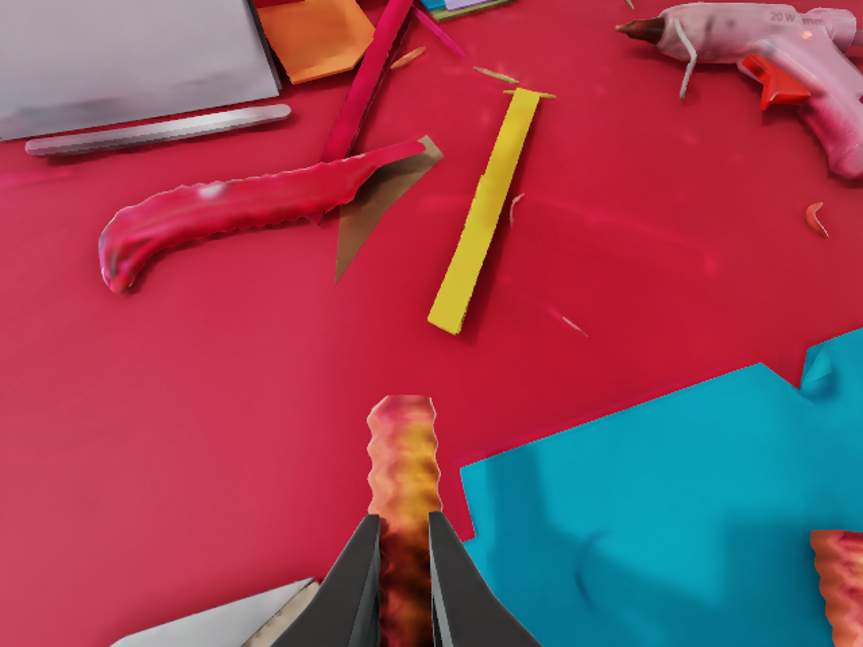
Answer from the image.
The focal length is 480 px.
Distance and direction, both horizontal and vertical, from the gripper's aim to the thin whitish rod located at (x=147, y=134)? Spell it out. left twelve centimetres, then up eight centimetres
Depth reading at the thin whitish rod located at (x=147, y=134)? Spell it out. twenty-two centimetres
Along the gripper's pointing direction, how far is the fingertip plane from the orange sheet located at (x=324, y=45)? Spell it out. twenty centimetres
Closer to the TCP: the red strip located at (x=352, y=120) or the yellow strip located at (x=467, y=255)? the yellow strip
L/R offset to the pink hot glue gun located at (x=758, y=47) from the tips? Spell it out. right nineteen centimetres
Should the jaws be shifted right to match up with the orange sheet located at (x=324, y=45)? no
From the tips of the fingers, how far forward along the approach axis is the pink hot glue gun? Spell it out. nineteen centimetres
Using the camera on the wrist, should the hand be nudged up or down to point right at the orange sheet located at (x=324, y=45)? up
